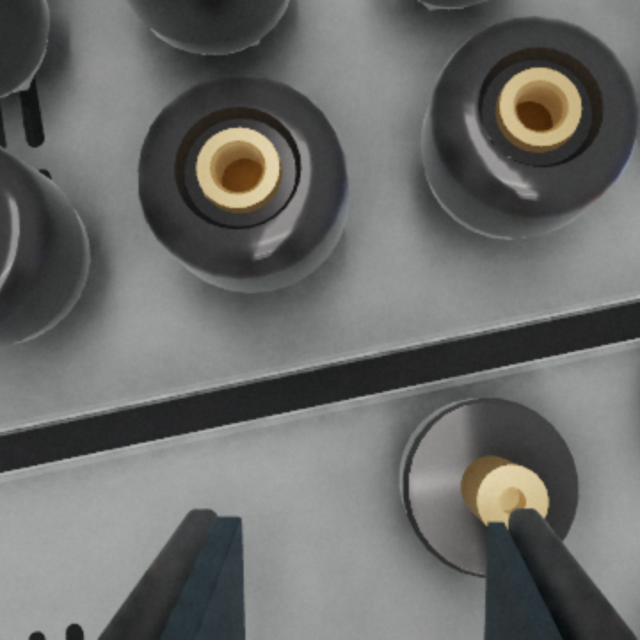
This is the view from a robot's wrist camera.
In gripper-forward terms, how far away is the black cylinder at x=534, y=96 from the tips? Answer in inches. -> About 1.1 in.
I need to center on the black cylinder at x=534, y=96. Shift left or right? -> Right.
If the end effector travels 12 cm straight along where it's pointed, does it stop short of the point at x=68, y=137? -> No.
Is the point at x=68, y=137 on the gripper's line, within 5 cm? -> No.
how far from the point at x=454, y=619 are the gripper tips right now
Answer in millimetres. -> About 57 mm.
